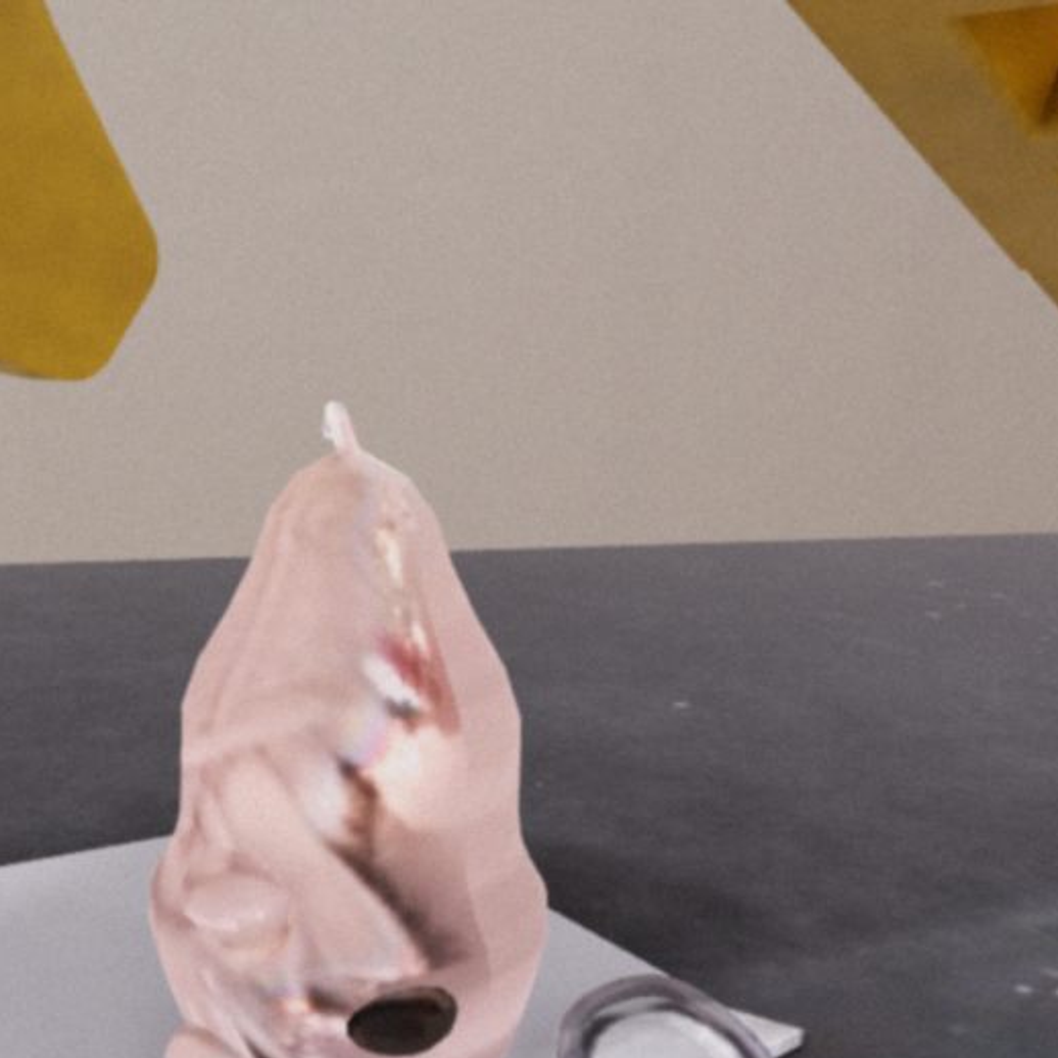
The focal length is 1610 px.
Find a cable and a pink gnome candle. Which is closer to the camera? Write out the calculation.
Cable: at (652, 983), depth ~ 23.3 cm
Pink gnome candle: at (389, 764), depth ~ 19.5 cm
Compare the depths: 19.5 < 23.3
Closer to the camera: pink gnome candle
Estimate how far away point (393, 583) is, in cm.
20.1
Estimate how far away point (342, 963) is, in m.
0.197
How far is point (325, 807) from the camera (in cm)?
19.5
